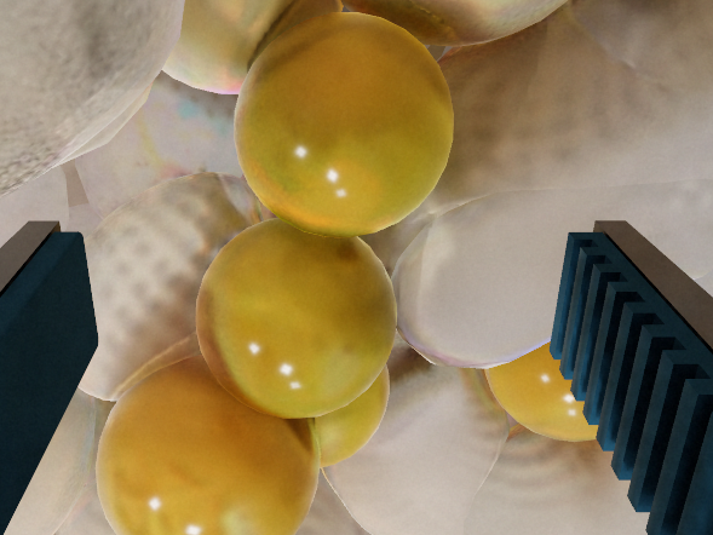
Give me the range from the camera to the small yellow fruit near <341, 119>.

The camera is 136 mm from the small yellow fruit near <341, 119>.

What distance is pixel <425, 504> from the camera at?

It's roughly 242 mm from the lens.

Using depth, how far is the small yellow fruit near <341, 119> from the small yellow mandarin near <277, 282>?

39 mm or so.

